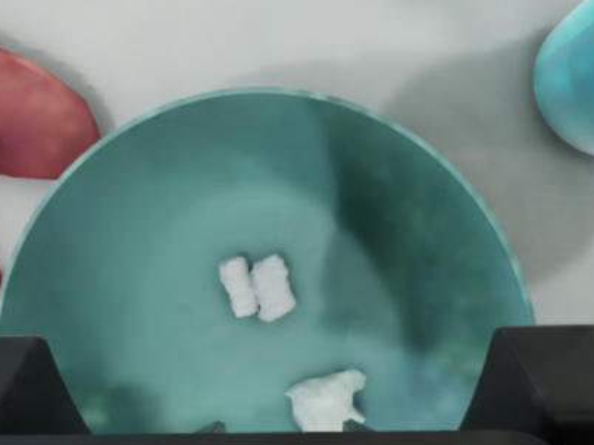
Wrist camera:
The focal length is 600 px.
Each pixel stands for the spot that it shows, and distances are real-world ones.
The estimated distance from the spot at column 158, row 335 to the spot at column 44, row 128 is 9.6 centimetres.
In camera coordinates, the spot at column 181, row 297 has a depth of 24.9 centimetres.
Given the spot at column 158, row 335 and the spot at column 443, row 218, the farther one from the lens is the spot at column 158, row 335.
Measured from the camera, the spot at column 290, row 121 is 20.9 centimetres away.
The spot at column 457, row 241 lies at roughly 21.3 centimetres from the camera.
